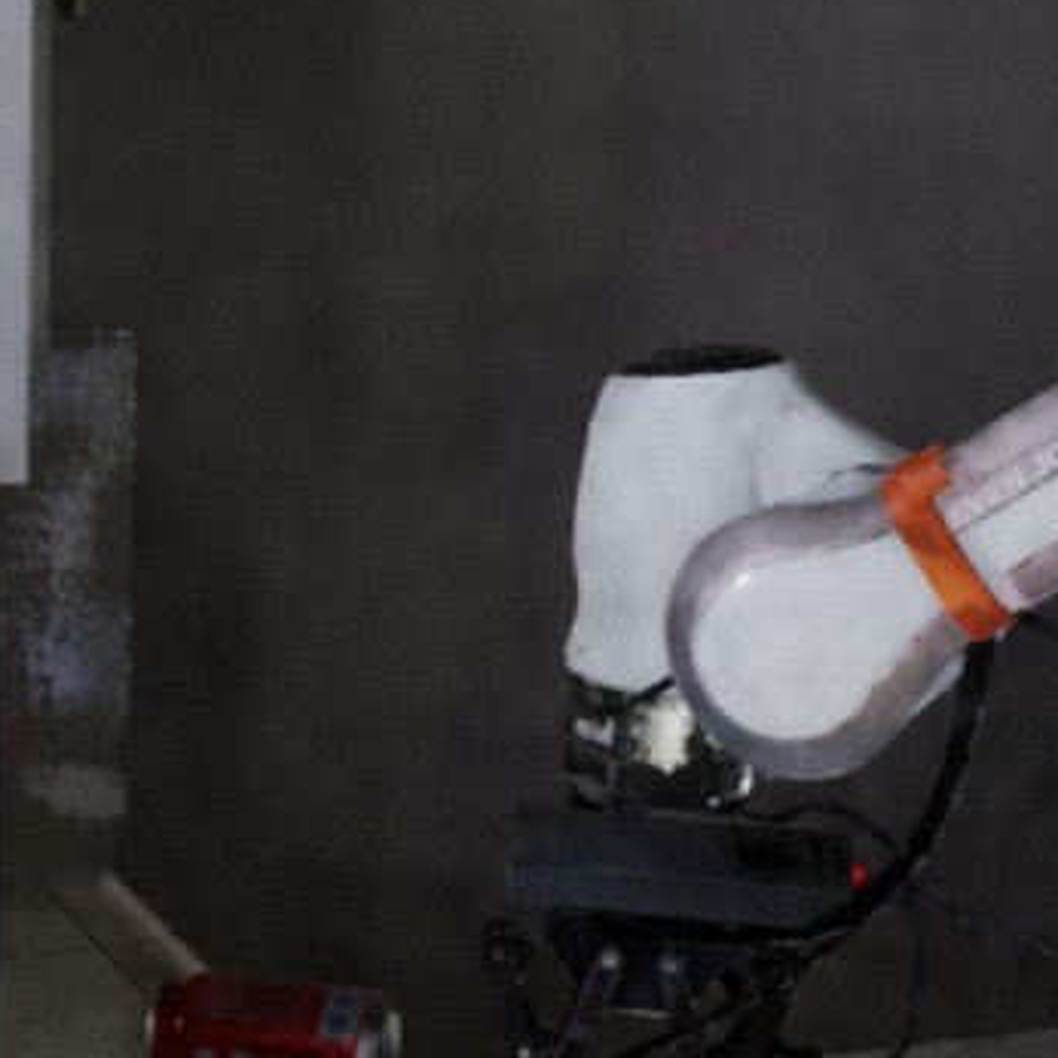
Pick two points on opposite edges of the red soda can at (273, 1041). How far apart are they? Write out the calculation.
True size ≈ 13.1 cm
Endpoints: (150, 1026), (397, 1057)
Size in pixels = √((397 - 150)² + (1057 - 1026)²) = 249 px
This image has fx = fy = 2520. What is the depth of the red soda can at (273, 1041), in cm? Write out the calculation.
Depth = focal length × true size / size in pixels = 2520 × 13.1 / 249 = 132.6 cm
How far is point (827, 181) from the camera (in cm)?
184.1
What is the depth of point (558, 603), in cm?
182.1
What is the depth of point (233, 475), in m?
1.679
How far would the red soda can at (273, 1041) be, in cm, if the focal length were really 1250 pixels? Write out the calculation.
Depth = focal length × true size / size in pixels = 1250 × 13.1 / 249 = 65.8 cm
